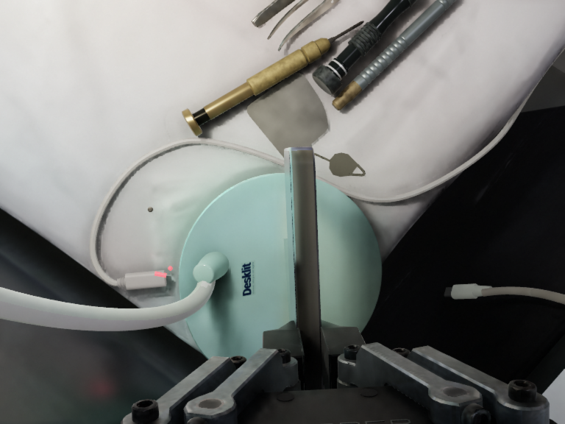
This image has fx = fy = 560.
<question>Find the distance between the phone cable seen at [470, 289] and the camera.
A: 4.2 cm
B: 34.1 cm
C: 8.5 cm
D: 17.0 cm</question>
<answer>B</answer>
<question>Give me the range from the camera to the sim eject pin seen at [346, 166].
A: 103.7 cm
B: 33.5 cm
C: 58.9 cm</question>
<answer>B</answer>
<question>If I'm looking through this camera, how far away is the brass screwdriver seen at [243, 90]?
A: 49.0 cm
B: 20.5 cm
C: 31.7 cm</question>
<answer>C</answer>
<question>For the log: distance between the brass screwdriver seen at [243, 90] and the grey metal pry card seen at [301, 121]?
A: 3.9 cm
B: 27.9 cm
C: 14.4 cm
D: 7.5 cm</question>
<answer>A</answer>
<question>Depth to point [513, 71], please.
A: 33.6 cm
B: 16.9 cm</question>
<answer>A</answer>
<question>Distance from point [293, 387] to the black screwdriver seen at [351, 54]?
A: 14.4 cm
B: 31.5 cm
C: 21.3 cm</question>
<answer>C</answer>
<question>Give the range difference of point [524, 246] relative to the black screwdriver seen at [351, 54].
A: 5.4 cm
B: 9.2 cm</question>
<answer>A</answer>
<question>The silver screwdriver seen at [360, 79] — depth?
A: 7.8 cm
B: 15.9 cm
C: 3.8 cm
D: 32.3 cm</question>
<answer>D</answer>
